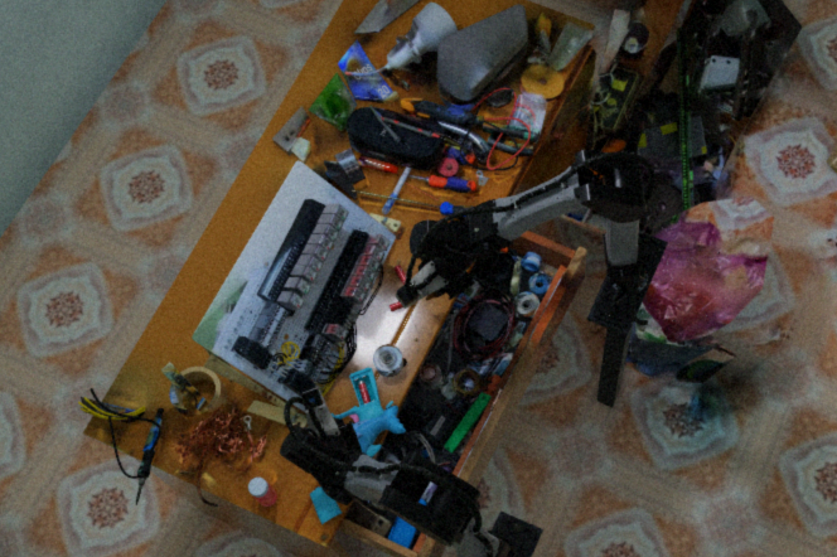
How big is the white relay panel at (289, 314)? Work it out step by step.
Real size ≈ 40.9 cm
Edges: (247, 387), (356, 204)
Size in pixels = √((356 − 247)² + (387 − 204)²) = 213 px
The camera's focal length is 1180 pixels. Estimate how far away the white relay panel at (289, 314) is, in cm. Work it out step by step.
Distance from the camera = focal length × real size ÷ size in pixels = 1180 × 40.9 ÷ 213 = 226.6 cm
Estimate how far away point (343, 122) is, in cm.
243.6
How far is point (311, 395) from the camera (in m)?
2.046
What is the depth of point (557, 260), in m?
2.422
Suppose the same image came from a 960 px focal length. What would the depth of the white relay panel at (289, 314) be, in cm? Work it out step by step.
Distance from the camera = focal length × real size ÷ size in pixels = 960 × 40.9 ÷ 213 = 184.3 cm
